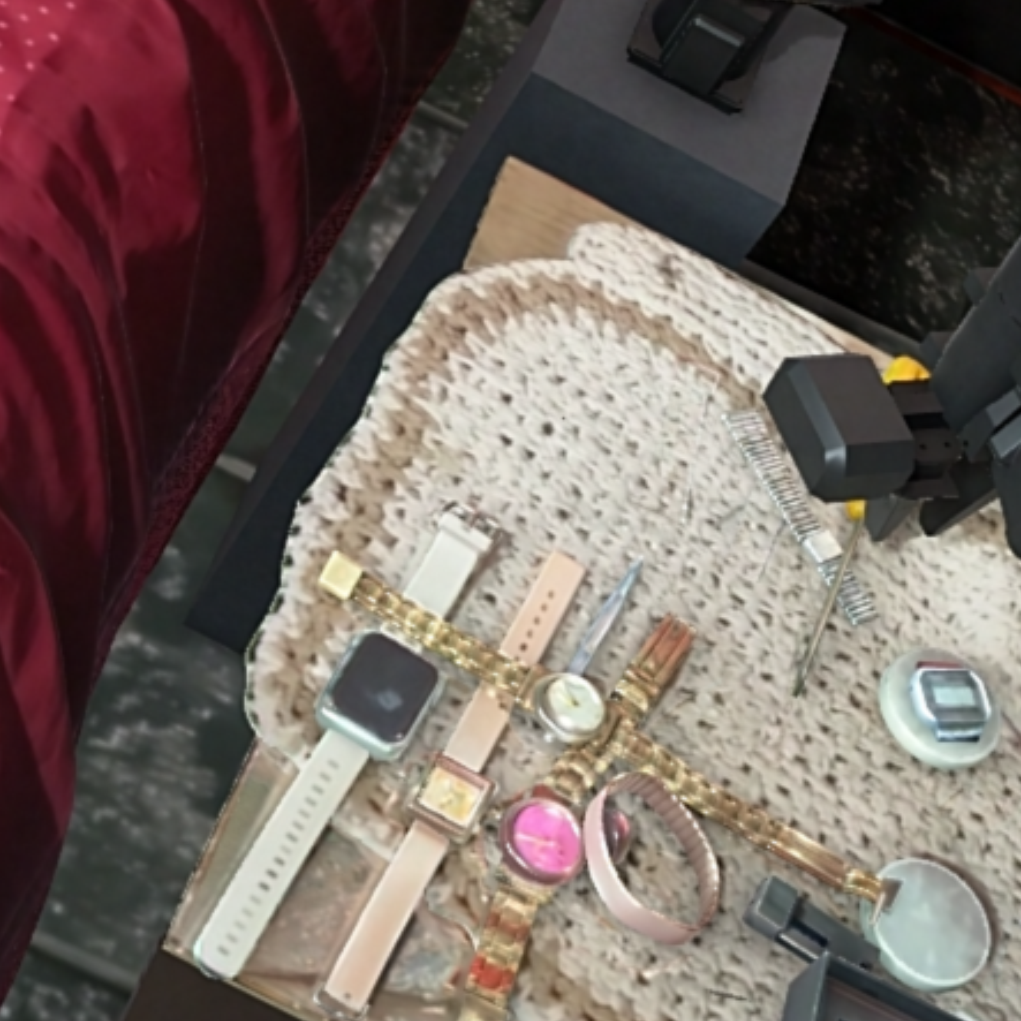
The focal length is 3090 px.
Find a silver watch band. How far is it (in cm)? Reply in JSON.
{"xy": [740, 427], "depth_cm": 141.2}
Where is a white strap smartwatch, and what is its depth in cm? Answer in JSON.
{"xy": [353, 706], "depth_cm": 124.2}
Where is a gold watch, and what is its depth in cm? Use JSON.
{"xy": [542, 690], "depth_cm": 127.8}
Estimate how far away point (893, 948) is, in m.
1.268
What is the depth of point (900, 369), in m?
1.446
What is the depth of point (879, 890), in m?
1.279
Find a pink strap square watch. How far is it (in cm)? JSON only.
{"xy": [443, 810], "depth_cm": 123.5}
